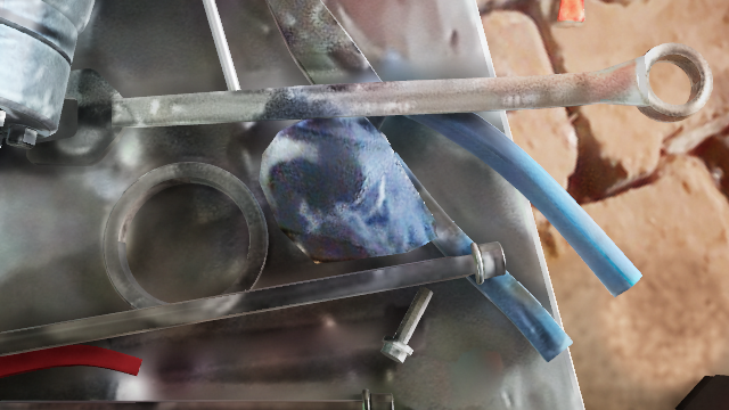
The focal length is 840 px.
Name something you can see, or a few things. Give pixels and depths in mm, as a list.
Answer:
- hex flange bolt [423, 295]: 325 mm
- thin metal rod [234, 81]: 337 mm
- blue rag [351, 206]: 312 mm
- blue handled pliers [500, 157]: 324 mm
- steel ring [169, 179]: 326 mm
- combination spanner [103, 100]: 330 mm

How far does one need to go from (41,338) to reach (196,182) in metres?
0.08

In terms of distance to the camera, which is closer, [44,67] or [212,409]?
[44,67]

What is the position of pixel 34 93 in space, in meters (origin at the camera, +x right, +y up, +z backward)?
(-0.112, 0.038, -0.285)

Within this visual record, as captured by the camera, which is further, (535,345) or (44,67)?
(535,345)

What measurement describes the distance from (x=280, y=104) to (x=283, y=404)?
4.48 inches

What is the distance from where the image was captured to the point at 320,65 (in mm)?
337

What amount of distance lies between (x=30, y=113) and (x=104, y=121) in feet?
0.15

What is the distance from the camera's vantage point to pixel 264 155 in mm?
322

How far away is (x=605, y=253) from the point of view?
0.32m

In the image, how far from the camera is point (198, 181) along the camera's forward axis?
332 mm

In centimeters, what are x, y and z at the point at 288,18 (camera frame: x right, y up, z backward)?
(-3.1, 7.5, -34.0)

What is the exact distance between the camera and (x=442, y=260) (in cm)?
31.8

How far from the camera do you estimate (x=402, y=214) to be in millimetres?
319

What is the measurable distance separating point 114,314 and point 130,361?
2.3 centimetres

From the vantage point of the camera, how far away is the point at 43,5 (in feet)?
0.94

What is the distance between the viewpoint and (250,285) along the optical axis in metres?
0.32
